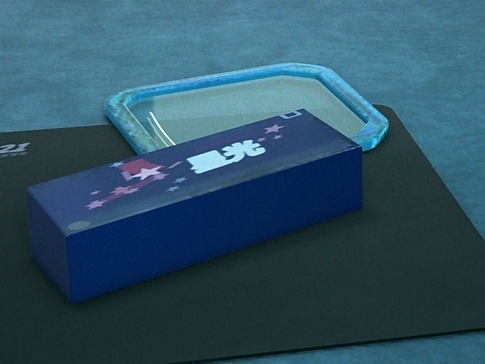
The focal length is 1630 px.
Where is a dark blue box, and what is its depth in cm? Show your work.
Location: (314, 173)
Edges: (31, 250), (362, 156)
Span in pixels = sqrt((362 - 31)**2 + (250 - 156)**2) = 344 px
Physical span ~ 17.2 cm
Depth = focal length * physical span / span in pixels = 1630 * 17.2 / 344 = 81.5 cm
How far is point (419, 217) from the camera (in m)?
0.819
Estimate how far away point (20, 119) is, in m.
0.922
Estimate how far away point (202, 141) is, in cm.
81.6
